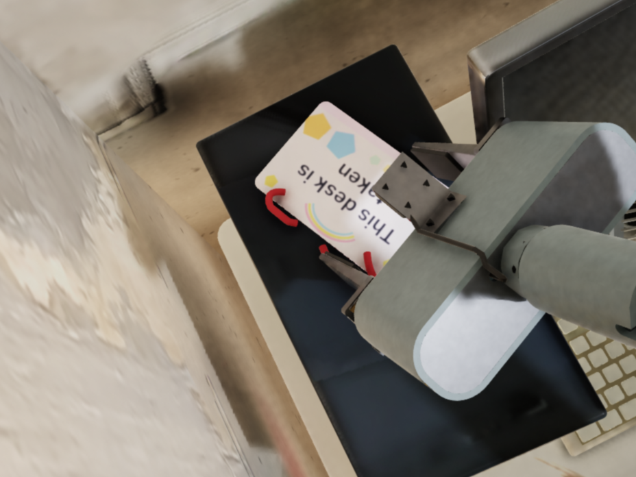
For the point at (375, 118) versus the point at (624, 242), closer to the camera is the point at (624, 242).
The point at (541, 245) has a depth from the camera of 41.9 centimetres.
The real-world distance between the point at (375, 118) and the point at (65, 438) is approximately 37.1 centimetres.
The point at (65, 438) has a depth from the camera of 36.3 centimetres.
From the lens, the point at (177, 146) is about 84.9 centimetres away.
